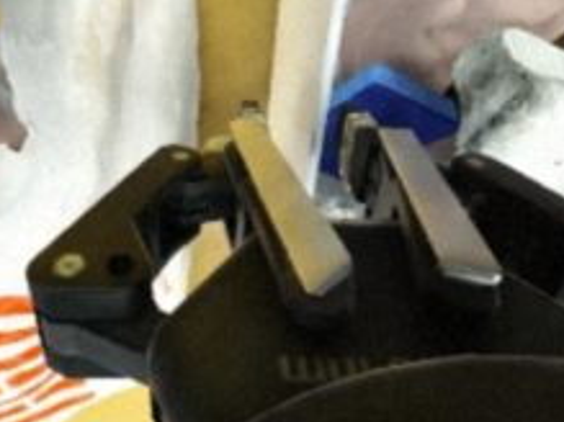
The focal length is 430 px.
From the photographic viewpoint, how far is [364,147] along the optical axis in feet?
0.465

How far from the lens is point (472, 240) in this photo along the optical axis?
3.48 inches

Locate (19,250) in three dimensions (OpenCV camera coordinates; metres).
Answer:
(-0.133, 0.017, 0.201)

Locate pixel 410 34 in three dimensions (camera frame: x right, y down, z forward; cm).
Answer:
(6.7, -10.0, 23.2)

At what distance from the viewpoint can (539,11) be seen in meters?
0.205

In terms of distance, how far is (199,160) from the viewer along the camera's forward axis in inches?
4.54

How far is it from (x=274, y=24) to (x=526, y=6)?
0.146m

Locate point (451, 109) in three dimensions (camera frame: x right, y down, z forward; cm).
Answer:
(9.5, -6.5, 26.1)

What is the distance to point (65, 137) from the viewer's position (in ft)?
0.584

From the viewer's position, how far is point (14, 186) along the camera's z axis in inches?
7.77

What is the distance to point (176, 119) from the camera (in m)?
0.272

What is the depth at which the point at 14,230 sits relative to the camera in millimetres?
195

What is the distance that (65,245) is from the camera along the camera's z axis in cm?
8.3
